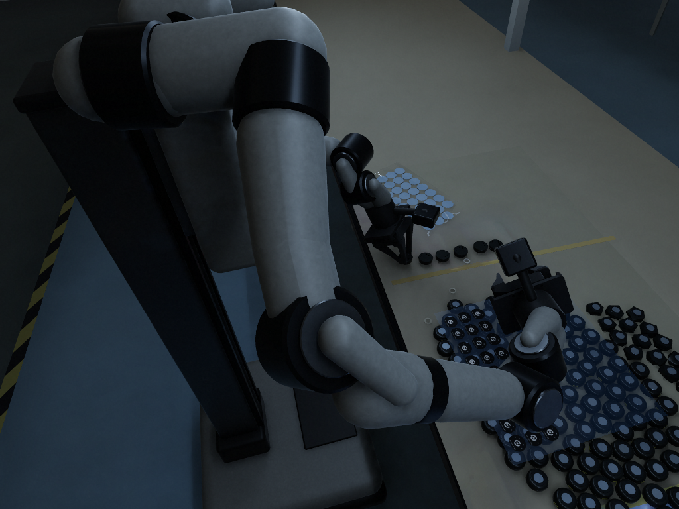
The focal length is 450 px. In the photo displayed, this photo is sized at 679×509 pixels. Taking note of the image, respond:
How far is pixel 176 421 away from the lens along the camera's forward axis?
1.531 metres

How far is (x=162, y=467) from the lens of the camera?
1.428m

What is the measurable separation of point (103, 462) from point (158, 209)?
118.5cm

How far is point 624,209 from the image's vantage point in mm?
1041

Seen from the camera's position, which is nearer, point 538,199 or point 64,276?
point 538,199

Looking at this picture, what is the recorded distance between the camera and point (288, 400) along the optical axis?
134.2 cm

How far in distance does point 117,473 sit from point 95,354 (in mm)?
498

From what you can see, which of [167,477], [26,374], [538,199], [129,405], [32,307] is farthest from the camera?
[32,307]

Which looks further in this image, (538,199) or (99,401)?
(99,401)

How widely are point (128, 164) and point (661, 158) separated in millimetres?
1249

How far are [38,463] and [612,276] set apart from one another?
172.7cm

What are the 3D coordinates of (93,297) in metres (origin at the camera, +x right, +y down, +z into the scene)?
(-1.055, 0.183, 1.947)

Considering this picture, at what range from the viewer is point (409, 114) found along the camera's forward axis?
1398mm

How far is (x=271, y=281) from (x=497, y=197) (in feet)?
2.833

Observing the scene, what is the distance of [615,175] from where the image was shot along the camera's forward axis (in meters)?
1.131

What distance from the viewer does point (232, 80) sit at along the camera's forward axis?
0.403 metres

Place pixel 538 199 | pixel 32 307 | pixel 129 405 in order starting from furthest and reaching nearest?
pixel 32 307 → pixel 129 405 → pixel 538 199

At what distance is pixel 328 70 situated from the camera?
417 millimetres

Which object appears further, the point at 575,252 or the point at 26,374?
the point at 26,374

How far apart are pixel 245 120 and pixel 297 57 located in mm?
68

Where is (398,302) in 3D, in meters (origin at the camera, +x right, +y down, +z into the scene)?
(0.117, 0.094, 0.893)

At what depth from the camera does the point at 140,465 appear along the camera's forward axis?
1.436 metres

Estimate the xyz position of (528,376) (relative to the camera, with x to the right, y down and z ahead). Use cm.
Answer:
(21.1, 13.7, 50.8)
